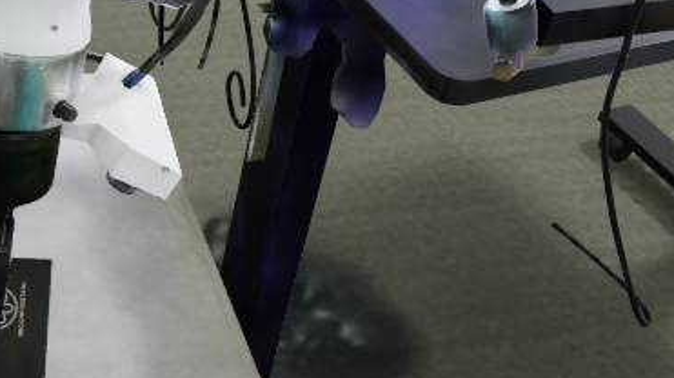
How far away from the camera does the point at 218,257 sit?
1722 millimetres

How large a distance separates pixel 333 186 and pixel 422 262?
0.201 m

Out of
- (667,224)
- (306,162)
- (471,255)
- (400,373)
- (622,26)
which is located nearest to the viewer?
(622,26)

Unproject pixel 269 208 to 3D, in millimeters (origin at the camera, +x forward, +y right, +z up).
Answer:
(1268, -71, -20)

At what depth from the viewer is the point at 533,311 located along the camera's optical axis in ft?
5.826

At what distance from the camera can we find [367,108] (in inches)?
41.26

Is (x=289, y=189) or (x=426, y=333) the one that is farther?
(x=426, y=333)

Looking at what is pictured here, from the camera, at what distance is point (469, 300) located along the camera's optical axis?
176.5cm

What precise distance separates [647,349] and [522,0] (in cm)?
121.1

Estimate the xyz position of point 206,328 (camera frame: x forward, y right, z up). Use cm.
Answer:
(99.7, -10.9, -11.6)

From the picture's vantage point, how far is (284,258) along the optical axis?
1.316 metres

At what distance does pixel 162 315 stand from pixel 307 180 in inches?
11.82

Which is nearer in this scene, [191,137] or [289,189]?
[289,189]

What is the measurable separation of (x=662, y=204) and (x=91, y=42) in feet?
3.346

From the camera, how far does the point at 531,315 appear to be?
176.9 cm

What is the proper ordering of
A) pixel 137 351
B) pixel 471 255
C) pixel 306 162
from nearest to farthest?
pixel 137 351, pixel 306 162, pixel 471 255

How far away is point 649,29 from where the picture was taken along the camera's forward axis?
69.7cm

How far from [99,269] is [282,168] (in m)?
0.270

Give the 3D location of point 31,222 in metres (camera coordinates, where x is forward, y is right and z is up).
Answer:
(1.049, -0.271, -0.030)

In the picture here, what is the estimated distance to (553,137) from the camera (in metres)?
2.145

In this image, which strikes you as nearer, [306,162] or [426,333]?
[306,162]

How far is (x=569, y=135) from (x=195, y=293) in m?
1.269

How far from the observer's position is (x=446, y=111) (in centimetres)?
213.6
